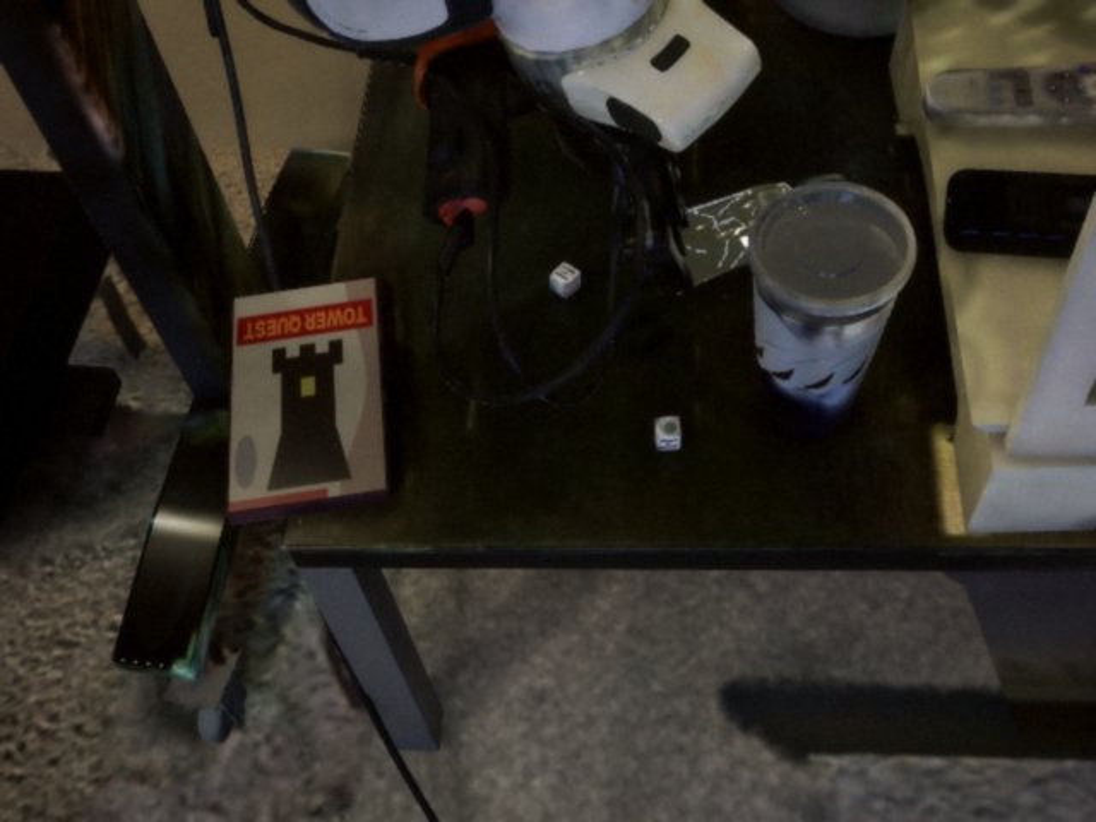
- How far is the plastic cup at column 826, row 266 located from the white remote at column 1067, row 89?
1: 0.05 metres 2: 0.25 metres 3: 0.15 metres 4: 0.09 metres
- 2: 0.25 metres
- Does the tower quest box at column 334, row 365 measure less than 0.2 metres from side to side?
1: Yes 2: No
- 1: Yes
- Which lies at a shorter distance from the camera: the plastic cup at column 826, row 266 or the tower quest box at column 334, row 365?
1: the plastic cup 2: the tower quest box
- 1: the plastic cup
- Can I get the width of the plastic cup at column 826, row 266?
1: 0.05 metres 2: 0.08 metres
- 2: 0.08 metres
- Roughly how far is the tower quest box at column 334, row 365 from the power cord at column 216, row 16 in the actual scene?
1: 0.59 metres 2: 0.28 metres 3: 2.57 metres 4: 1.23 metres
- 2: 0.28 metres
